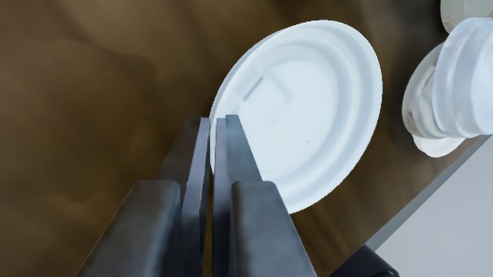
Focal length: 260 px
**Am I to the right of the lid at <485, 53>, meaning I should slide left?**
No

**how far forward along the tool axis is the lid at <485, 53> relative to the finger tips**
8.6 cm

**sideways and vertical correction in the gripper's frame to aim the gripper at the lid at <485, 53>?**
Right: 17.0 cm, up: 2.1 cm

